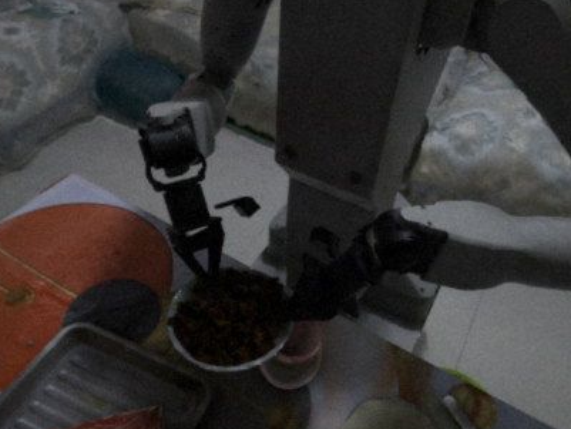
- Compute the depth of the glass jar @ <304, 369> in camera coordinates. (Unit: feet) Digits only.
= 3
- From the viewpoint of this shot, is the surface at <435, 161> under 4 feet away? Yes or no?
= no
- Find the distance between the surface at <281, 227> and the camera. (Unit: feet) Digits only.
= 5
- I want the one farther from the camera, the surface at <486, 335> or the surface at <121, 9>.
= surface at <121, 9>
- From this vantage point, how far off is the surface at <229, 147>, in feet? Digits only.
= 7
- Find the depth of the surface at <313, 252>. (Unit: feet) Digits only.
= 4
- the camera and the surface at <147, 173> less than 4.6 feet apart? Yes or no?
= yes
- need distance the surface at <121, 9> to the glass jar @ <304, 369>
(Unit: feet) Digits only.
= 6
